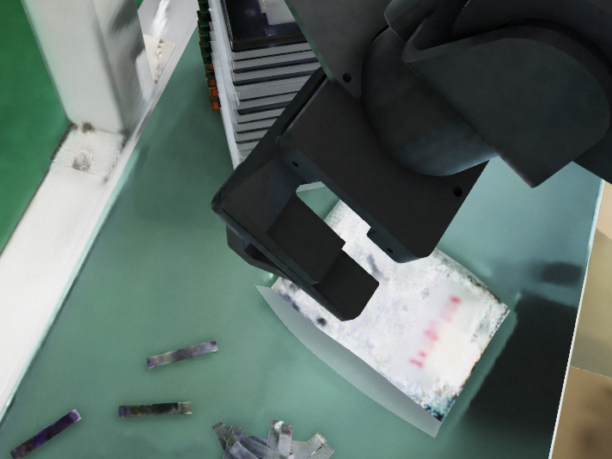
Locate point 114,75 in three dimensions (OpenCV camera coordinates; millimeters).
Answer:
(-122, -99, 571)

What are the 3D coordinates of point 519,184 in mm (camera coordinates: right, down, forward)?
(149, -31, 619)

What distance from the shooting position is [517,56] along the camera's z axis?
0.22m

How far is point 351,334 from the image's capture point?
21.62 inches

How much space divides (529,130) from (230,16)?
297 millimetres

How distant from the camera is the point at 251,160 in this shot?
0.31 m

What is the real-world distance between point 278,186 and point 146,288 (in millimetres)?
292

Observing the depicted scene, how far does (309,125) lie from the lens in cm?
29.3

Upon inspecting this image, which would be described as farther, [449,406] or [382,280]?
[382,280]

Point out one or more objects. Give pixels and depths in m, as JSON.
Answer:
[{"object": "white rail", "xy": [31, 301], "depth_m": 0.568}, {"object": "upright post", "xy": [110, 90], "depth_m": 0.583}, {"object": "thin dark strip", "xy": [123, 413], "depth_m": 0.529}]

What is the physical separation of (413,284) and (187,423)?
0.16 meters

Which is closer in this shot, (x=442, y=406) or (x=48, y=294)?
(x=442, y=406)

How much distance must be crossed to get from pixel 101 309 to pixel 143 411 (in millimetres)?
76

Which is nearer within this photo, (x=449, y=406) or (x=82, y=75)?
(x=449, y=406)

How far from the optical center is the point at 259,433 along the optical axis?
1.730ft

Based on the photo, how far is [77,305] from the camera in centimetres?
56.8

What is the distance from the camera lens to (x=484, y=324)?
0.55 meters

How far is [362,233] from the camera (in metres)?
0.58
